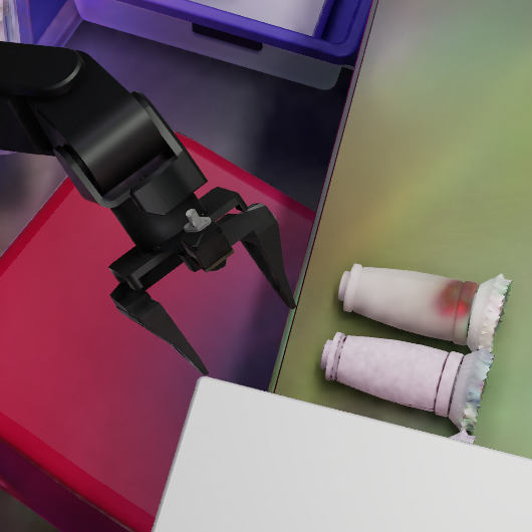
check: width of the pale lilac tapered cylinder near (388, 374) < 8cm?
Yes.
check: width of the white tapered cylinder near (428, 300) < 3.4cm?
No.
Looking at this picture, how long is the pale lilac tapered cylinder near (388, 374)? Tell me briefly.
The longest measurement of the pale lilac tapered cylinder near (388, 374) is around 10cm.
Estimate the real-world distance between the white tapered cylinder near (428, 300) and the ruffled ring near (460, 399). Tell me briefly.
distance from the white tapered cylinder near (428, 300) to the ruffled ring near (460, 399) is roughly 8cm
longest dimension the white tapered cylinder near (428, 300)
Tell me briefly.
Measured end to end, the white tapered cylinder near (428, 300) is approximately 10cm.
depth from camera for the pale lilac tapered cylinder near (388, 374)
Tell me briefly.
The pale lilac tapered cylinder near (388, 374) lies at roughly 183cm from the camera.
